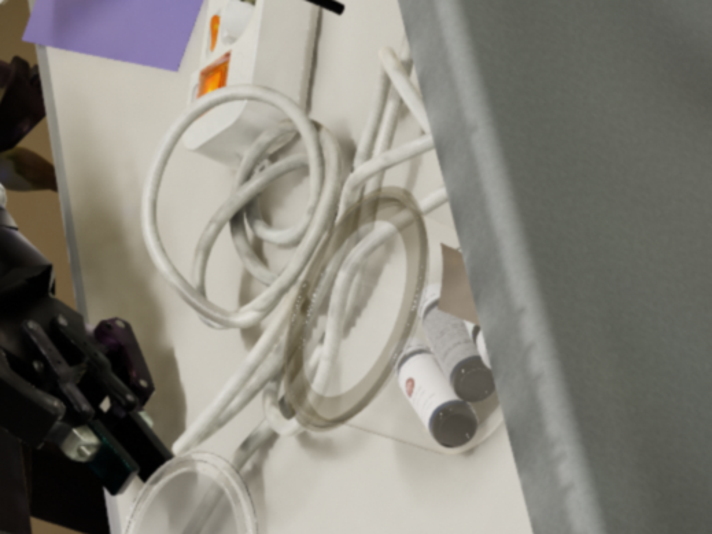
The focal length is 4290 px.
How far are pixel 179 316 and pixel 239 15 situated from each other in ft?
0.566

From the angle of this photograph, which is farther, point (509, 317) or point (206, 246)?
point (206, 246)

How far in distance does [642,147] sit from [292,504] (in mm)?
910

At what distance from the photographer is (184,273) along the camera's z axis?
2433 millimetres

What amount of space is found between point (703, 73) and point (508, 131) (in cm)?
12.5

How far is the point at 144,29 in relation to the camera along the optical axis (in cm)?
259.5

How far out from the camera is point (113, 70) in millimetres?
2620

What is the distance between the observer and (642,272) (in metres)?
1.276

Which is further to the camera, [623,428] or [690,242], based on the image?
[690,242]

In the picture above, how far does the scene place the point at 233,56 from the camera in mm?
2373

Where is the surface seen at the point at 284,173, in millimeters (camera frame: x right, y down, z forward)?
(-39, -51, 2334)

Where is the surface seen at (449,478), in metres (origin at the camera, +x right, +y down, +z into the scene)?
(0.045, 0.103, 2.088)

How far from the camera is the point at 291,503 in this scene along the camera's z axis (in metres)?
2.224

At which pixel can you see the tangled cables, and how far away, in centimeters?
[382,109], 224.9 centimeters

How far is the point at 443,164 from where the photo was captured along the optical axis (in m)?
1.298

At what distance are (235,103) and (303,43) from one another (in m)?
0.054

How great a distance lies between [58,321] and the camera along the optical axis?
234.0cm

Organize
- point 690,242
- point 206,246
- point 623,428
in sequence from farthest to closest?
point 206,246 > point 690,242 > point 623,428
